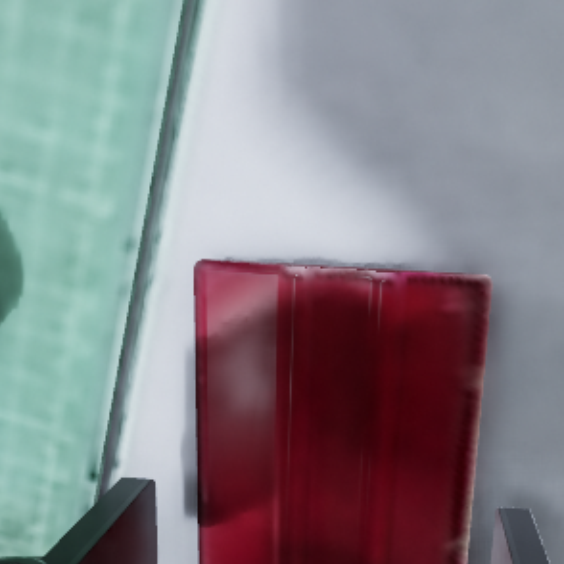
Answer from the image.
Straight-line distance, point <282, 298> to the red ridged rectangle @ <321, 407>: 25 mm.
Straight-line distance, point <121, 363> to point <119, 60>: 62 mm.
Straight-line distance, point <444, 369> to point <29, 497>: 100 mm.
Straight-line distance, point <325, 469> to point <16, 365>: 71 mm.
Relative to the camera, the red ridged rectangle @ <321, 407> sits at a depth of 156 mm.
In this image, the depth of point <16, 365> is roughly 168 mm.
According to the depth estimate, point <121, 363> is 166 mm from the camera.
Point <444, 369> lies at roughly 151 mm from the camera.
